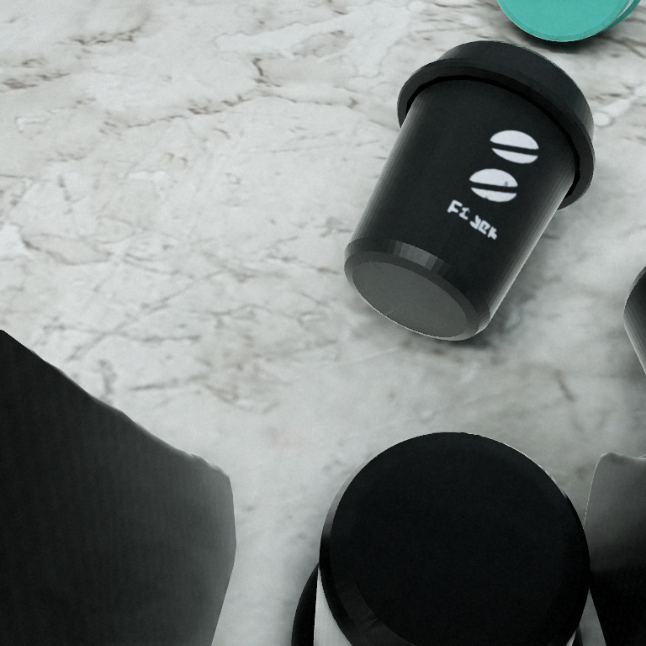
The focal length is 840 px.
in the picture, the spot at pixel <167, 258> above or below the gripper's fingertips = above
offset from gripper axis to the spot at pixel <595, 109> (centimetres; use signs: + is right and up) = (4.0, 1.8)
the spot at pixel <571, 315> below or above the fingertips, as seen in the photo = above
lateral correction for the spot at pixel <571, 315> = right
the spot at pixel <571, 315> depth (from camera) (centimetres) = 14.6
